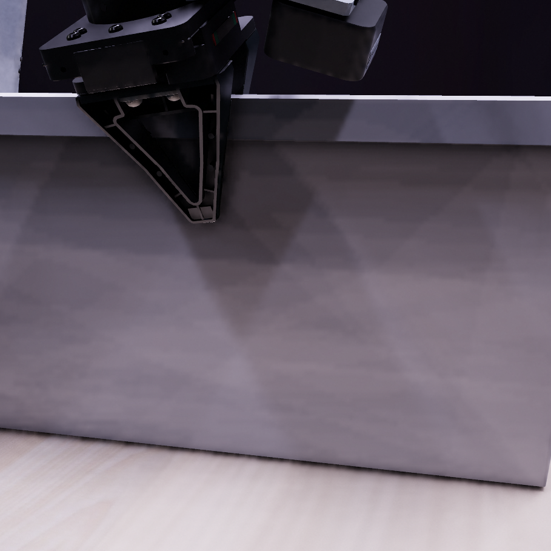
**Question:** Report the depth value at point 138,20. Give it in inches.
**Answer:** 14.5

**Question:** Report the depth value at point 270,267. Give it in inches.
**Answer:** 17.1

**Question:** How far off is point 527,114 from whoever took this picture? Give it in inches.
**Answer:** 14.7

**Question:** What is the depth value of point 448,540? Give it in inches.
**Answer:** 14.9

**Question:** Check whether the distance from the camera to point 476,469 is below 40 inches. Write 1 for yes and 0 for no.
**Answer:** 1

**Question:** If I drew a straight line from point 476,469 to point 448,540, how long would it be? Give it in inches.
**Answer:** 2.5

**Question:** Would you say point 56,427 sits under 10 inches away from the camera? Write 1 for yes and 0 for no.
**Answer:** 0

